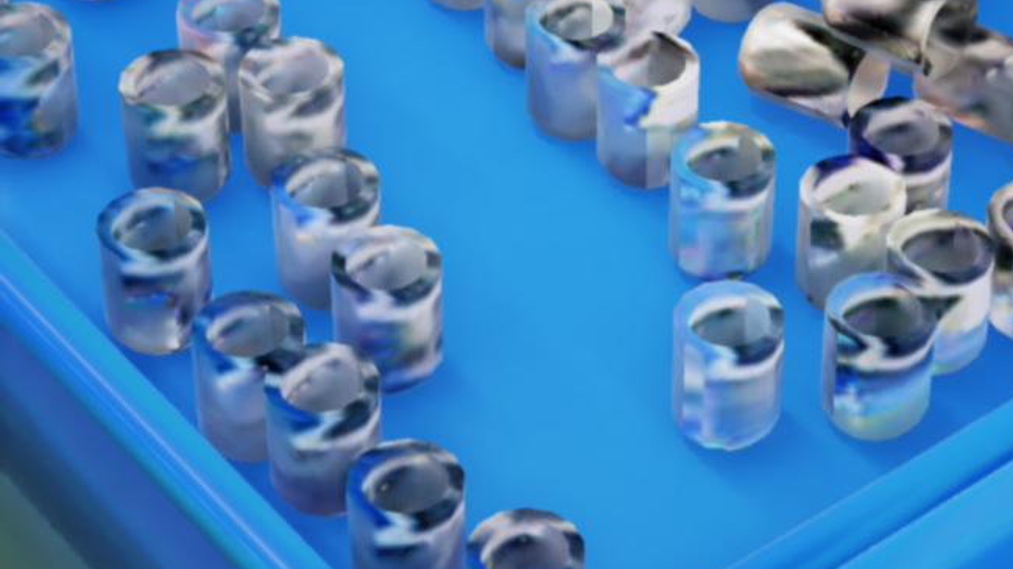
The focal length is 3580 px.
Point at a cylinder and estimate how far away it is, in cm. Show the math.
Position in the image: (720, 176)
Edge pixels: (670, 200), (772, 203)
Apparent span = sqrt((772 - 670)^2 + (203 - 200)^2) = 102 px
Actual span: about 2.4 cm
Distance from the camera = focal length * actual span / apparent span = 3580 * 2.4 / 102 = 84.2 cm
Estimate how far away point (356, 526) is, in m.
0.75
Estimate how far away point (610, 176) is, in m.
0.88
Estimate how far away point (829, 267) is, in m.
0.83
